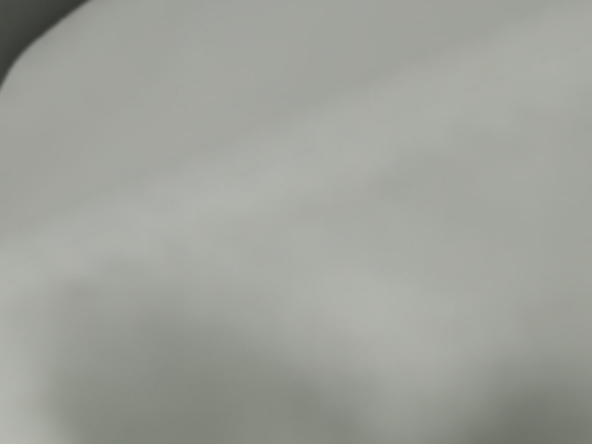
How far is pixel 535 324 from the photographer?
0.113 meters

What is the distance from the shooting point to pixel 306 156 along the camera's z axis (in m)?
0.107

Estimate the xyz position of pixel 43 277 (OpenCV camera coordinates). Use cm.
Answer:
(-4.2, 0.9, 13.0)

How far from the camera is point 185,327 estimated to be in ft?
0.421

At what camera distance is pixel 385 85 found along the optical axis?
0.339 ft

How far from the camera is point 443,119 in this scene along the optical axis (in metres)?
0.099

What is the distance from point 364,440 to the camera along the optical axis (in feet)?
0.444

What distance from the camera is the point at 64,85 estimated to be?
0.575ft

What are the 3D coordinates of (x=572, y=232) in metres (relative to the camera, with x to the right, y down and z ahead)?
(0.033, 0.001, 0.103)

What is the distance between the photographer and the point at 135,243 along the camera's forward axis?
12.1 cm

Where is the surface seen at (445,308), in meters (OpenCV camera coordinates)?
(0.020, 0.012, 0.114)

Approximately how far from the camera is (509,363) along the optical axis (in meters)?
0.118
